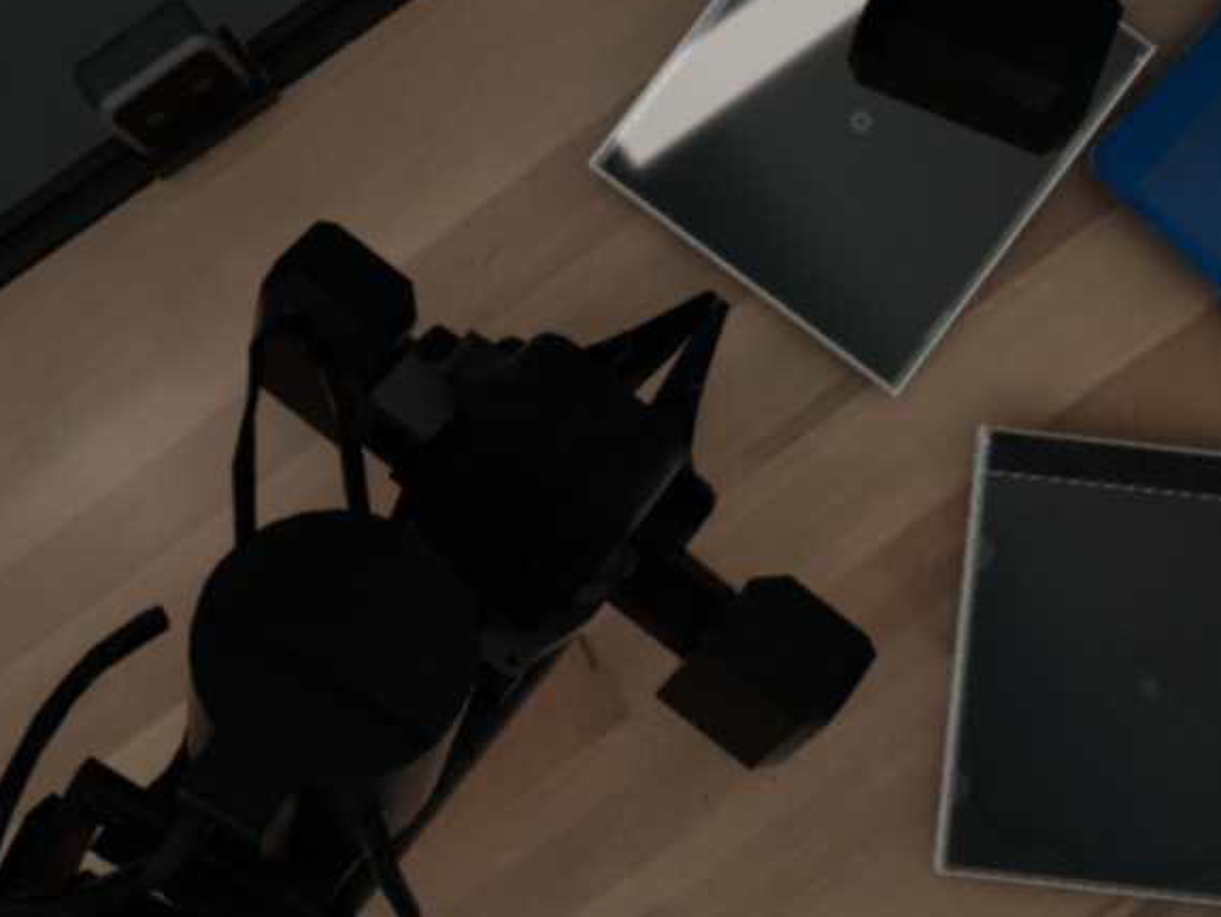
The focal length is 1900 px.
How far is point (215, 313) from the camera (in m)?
0.62
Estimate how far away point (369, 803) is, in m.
0.38
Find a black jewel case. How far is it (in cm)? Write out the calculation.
Position in the image: (1090, 584)
Opposite edges: (1132, 893), (1177, 447)
Size in pixels = √((1177 - 1132)² + (893 - 447)²) = 448 px
Real size ≈ 14.1 cm
Depth = focal length × real size / size in pixels = 1900 × 14.1 / 448 = 59.8 cm
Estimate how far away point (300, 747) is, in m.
0.37
